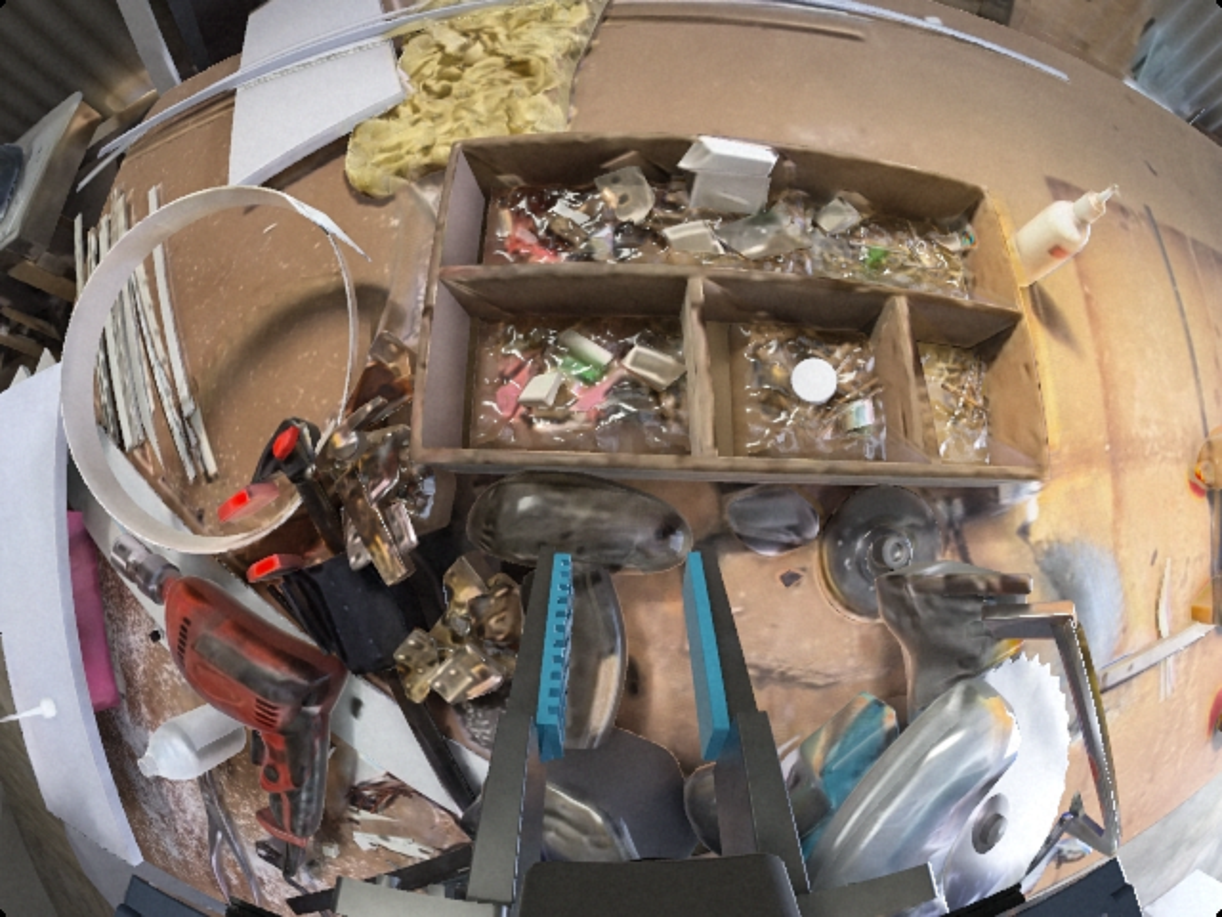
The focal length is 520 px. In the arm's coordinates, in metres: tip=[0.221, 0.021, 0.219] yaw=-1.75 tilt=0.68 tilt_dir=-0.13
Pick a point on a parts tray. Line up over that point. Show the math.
Parts tray: at (978, 232)
Spot straight below the gripper: (629, 541)
Offset right in the picture ≈ 0.258 m
Offset up in the picture ≈ 0.210 m
Picture right, in the arm's axes = (cos(yaw), sin(yaw)) = (cos(-1.75), sin(-1.75)) = (-0.178, -0.984)
Picture up, in the arm's axes = (-sin(yaw), cos(yaw)) = (0.984, -0.178)
Move = offset right × picture right + offset up × picture up = 0.258 × (-0.178, -0.984) + 0.210 × (0.984, -0.178) = (0.161, -0.291) m
New position = tip + move = (0.221, 0.021) + (0.161, -0.291) = (0.382, -0.270) m
Length of the move = √(0.161² + (-0.291)²) = 0.333 m
Lined up before moving (within 0.02 m)? 0.333 ≥ 0.02, so no
